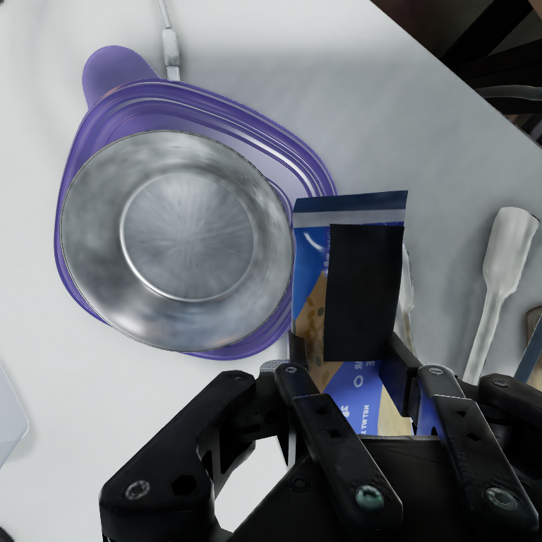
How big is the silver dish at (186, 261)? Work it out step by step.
Real span ≈ 13.3 cm
Edge pixels: (91, 155), (261, 326)
Apparent span = √((261 - 91)² + (326 - 155)²) = 241 px
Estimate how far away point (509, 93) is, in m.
0.27
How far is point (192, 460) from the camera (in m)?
0.08
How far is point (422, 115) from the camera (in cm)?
19.8
